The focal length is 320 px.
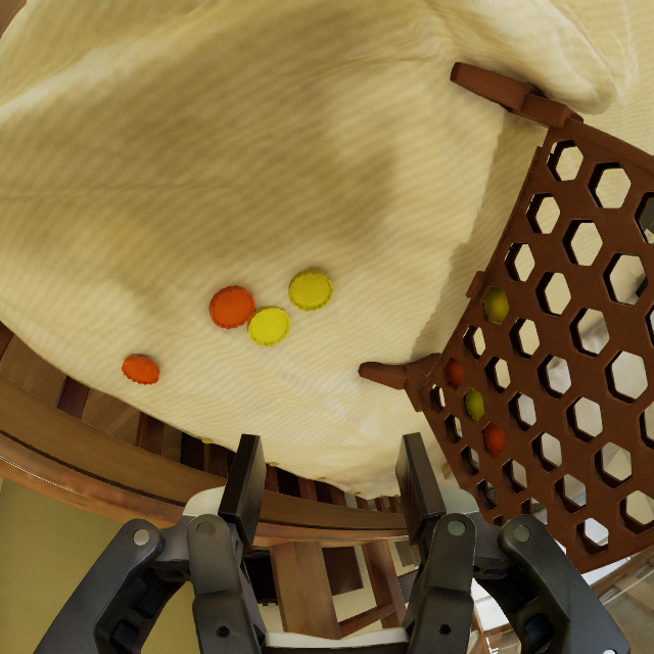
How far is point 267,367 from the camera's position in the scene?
253 millimetres

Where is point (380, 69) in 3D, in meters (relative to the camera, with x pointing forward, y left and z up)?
(0.119, -0.026, 0.125)

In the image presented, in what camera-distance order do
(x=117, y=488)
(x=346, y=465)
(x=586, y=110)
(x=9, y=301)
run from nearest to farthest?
(x=586, y=110)
(x=9, y=301)
(x=117, y=488)
(x=346, y=465)

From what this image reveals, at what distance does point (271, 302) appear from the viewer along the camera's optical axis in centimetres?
22.1

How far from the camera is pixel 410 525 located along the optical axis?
0.088 metres

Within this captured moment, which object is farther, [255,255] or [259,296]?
[259,296]

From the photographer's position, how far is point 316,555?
381 mm

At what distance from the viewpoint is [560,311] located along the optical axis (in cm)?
32.6

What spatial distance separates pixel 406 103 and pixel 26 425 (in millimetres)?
354

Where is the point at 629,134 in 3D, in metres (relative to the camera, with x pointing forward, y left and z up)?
(0.156, -0.277, 0.176)

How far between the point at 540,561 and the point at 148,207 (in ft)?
0.723

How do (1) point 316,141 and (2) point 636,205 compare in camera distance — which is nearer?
(2) point 636,205

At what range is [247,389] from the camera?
27.0 centimetres

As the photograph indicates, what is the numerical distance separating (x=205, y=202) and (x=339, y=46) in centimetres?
10.9

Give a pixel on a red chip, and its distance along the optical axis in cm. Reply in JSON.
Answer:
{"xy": [237, 313], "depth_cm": 21.3}

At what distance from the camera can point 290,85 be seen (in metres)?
0.108

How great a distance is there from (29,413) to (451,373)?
362 mm

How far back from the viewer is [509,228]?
171 millimetres

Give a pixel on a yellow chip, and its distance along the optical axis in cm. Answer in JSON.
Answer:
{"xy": [318, 286], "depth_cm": 22.4}
